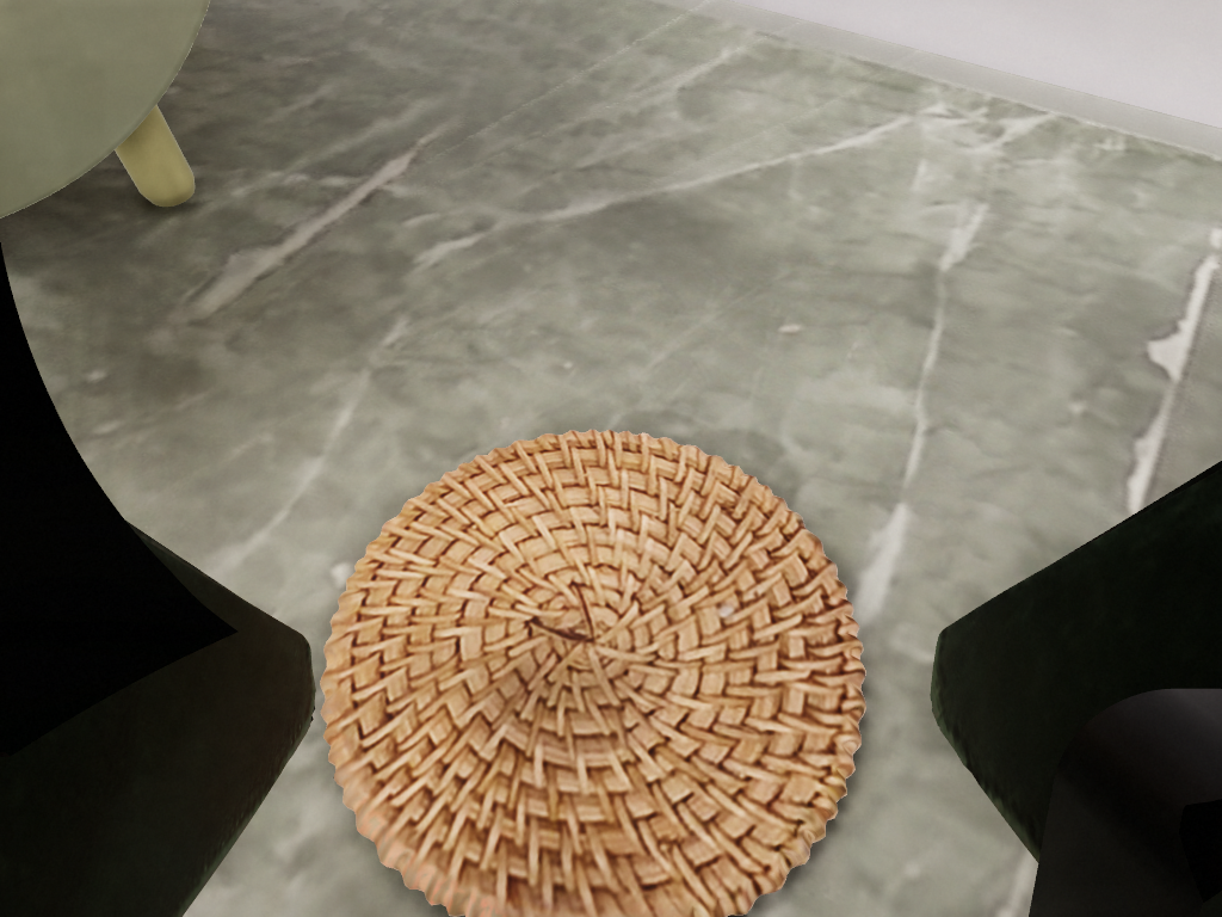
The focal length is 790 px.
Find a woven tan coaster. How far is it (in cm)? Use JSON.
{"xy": [529, 678], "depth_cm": 14.4}
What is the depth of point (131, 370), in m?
0.20
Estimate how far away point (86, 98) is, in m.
0.19
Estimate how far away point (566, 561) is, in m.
0.16
